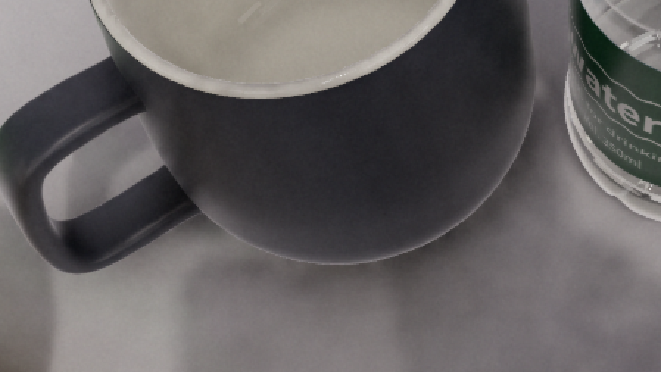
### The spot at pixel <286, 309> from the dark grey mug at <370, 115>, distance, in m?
0.085 m

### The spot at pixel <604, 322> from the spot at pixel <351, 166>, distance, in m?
0.082 m

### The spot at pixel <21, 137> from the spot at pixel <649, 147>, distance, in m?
0.126 m

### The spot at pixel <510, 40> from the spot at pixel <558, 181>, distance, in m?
0.060 m

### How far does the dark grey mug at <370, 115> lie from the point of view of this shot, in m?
0.217 m

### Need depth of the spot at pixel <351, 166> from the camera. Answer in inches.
9.0 in

